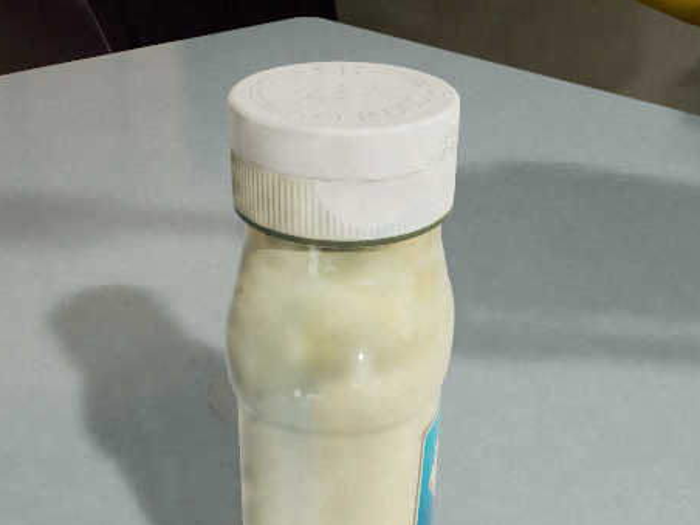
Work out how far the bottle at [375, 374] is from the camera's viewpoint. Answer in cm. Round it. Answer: 16 cm.
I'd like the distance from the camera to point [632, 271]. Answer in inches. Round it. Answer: 16 in.
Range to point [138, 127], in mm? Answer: 561 mm.
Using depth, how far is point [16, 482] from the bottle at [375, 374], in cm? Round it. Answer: 16 cm.
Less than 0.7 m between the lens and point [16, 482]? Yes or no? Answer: Yes.
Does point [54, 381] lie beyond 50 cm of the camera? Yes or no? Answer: No.
